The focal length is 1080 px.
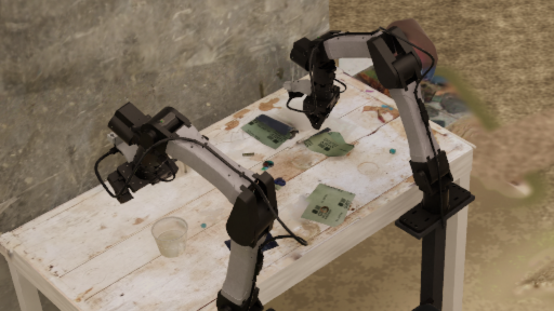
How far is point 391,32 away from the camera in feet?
7.932

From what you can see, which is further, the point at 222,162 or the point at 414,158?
the point at 414,158

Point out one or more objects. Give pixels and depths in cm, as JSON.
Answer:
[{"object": "flat green sandpaper sheet", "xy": [324, 194], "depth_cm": 275.2}, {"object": "folded green sandpaper", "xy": [275, 131], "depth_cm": 298.4}, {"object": "curled green sandpaper", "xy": [312, 143], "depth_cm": 291.3}]

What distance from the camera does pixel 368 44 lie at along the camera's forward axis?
251.2cm

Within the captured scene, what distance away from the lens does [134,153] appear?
7.361 feet

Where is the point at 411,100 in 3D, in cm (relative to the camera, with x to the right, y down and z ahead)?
(31.6, -12.8, 253.7)

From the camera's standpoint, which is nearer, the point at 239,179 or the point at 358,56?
the point at 239,179

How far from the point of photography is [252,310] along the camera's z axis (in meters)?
2.320

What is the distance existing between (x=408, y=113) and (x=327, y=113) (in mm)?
312

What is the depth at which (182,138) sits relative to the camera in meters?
2.071

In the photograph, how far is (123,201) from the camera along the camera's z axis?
223.1 centimetres

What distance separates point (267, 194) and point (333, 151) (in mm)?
830

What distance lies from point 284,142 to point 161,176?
740mm

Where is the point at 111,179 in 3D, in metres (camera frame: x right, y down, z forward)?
(-0.340, 0.050, 2.228)

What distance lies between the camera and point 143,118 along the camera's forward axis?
2157 millimetres

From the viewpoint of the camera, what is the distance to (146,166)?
86.02 inches

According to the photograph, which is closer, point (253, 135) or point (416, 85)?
point (416, 85)

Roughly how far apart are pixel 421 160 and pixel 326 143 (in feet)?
1.303
